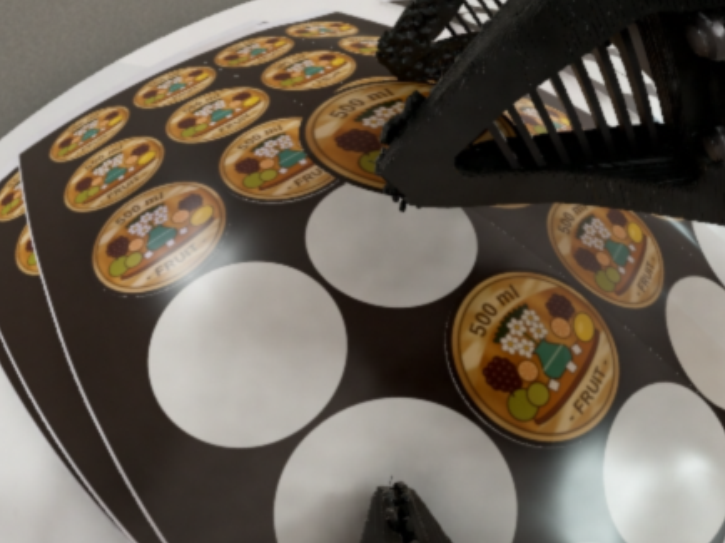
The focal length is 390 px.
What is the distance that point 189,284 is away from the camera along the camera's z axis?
124 mm

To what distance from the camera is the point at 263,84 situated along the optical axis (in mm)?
212

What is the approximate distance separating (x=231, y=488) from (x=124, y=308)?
7.3 cm

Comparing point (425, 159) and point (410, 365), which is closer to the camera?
point (425, 159)

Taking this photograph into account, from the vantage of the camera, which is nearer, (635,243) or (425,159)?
(425,159)

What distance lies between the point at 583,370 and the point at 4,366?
0.212 m

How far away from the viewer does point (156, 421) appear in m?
0.095

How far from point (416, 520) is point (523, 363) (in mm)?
62

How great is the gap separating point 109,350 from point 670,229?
240 millimetres

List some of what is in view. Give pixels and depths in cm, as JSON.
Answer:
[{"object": "black sticker sheets", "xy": [24, 328], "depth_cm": 11.2}, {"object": "black sticker sheet", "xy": [14, 380], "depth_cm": 10.1}]

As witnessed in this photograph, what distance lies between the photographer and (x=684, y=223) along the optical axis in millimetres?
149

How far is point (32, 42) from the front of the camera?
20.3cm

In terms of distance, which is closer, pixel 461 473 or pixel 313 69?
pixel 461 473

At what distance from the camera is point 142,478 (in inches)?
3.36

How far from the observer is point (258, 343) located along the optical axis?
0.368 feet

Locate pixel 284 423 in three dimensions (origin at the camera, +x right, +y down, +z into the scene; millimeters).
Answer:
(-21, 41, 98)

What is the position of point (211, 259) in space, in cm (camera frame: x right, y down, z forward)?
(-5.4, -0.4, 13.1)

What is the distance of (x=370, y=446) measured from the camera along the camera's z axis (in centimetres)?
9.5
